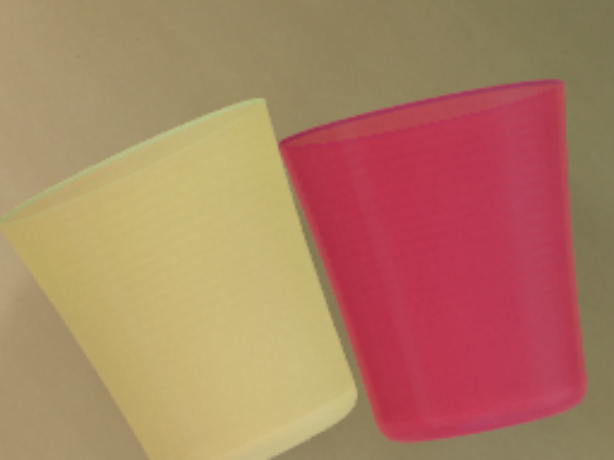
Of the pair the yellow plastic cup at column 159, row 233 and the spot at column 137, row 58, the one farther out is the spot at column 137, row 58.
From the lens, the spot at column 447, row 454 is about 0.50 metres away.
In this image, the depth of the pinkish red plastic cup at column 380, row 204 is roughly 0.45 metres.
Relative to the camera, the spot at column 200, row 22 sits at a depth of 0.52 metres.
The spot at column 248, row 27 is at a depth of 0.52 metres.
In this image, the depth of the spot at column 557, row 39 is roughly 0.52 metres.
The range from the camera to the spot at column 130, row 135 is 0.51 metres.
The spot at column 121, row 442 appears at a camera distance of 0.49 metres.
